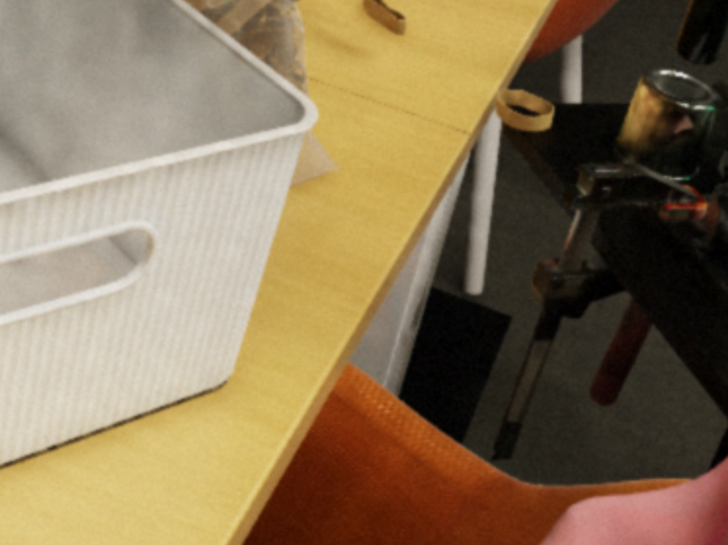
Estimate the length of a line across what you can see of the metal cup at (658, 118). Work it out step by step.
Physical size: about 5.9 cm
Opposite edges: (628, 107), (708, 137)
Size in the image = sqrt((708 - 628)^2 + (137 - 107)^2) = 85 px
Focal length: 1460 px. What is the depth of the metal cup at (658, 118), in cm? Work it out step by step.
Distance from the camera = focal length * physical size / size in the image = 1460 * 5.9 / 85 = 101.3 cm
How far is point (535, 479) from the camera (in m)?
1.882
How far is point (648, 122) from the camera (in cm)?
102.3
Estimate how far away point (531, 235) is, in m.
2.398
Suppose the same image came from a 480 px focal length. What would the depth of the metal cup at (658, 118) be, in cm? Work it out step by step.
Distance from the camera = focal length * physical size / size in the image = 480 * 5.9 / 85 = 33.3 cm
